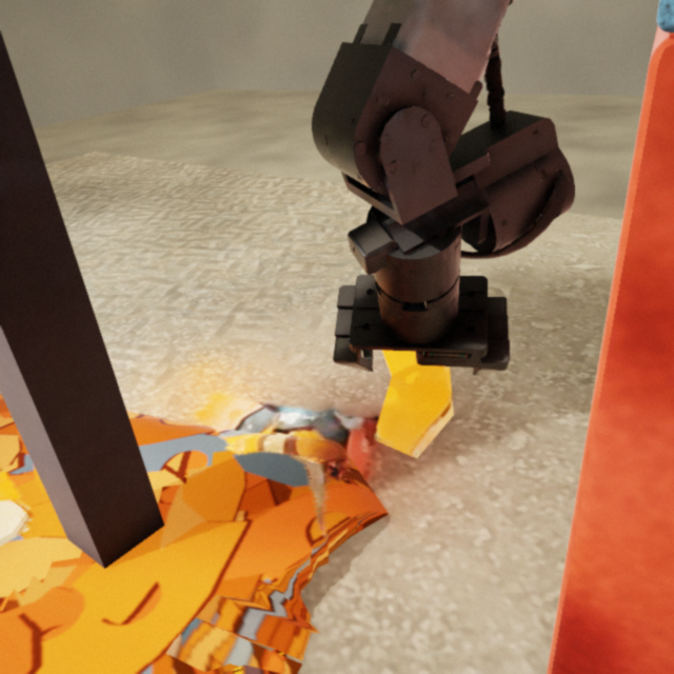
Tell me the distance between the camera and the spot at pixel 356,239. [m] Digits only. -> 0.337
Please tell me the depth of the spot at pixel 30,466 as seen from the camera. [m] Digits only. -> 0.464
Camera-to-spot at pixel 443,189 range? [m] Digits only. -> 0.310
Tell me the distance from the viewpoint to the spot at pixel 314,472. [m] Digits only. -> 0.426
Let me know the depth of the spot at pixel 648,535. [m] Digits only. -> 0.225
Depth estimate for the spot at pixel 273,544, please. [m] Digits only. -> 0.364
